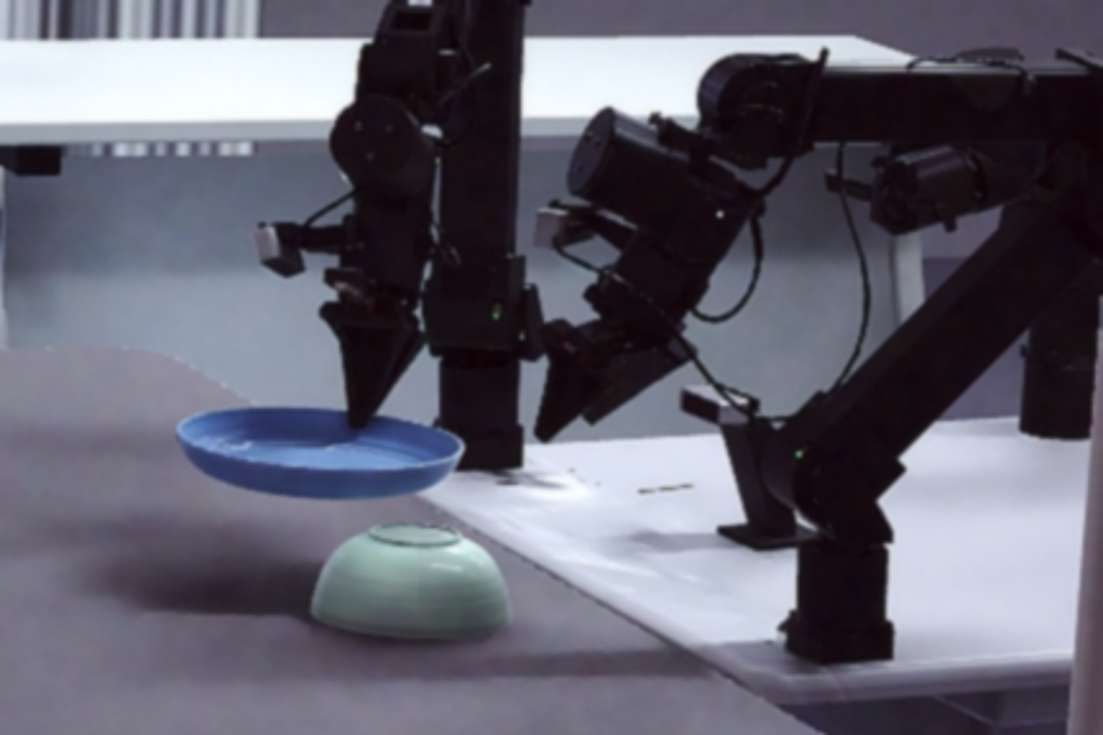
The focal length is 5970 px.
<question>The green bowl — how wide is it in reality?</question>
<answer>0.12 m.</answer>
